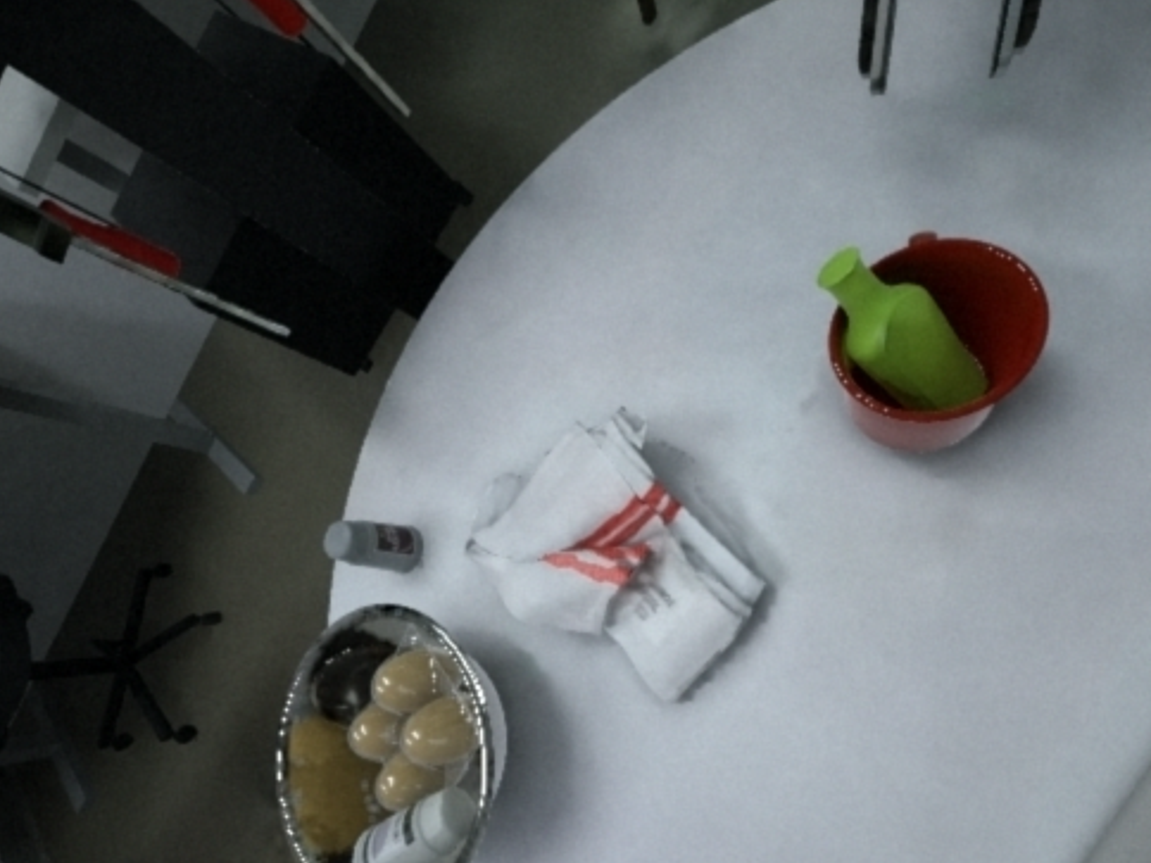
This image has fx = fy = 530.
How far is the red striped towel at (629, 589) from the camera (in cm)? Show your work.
Physical size ≈ 18.3 cm
Edges: (537, 461), (694, 681)
Size in the image = √((694 − 537)² + (681 − 461)²) = 270 px
Distance = focal length × physical size ÷ size in the image = 530 × 18.3 ÷ 270 = 35.9 cm
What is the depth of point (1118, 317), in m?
0.290
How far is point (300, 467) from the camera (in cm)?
170.5
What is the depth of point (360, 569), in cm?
49.8
